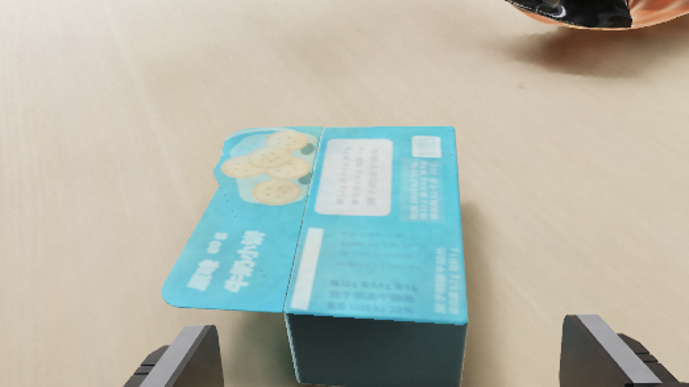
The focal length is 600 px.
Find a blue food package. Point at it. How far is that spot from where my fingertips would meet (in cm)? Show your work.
Where the fingertips would meet: pixel (388, 345), depth ≈ 15.6 cm
Blue food package: pixel (386, 234), depth ≈ 21.7 cm
Ahead = object depth - fingertip depth = 21.7 - 15.6 = 6.1 cm
Right of the fingertips ≈ 0.4 cm
Down from the fingertips ≈ -3.4 cm
Total distance = √(ahead² + right² + down²) = √(6.1² + 0.4² + (-3.4)²) = 7.0 cm
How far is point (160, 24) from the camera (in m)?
0.487
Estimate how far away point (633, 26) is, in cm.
40.7
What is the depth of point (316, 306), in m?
0.194
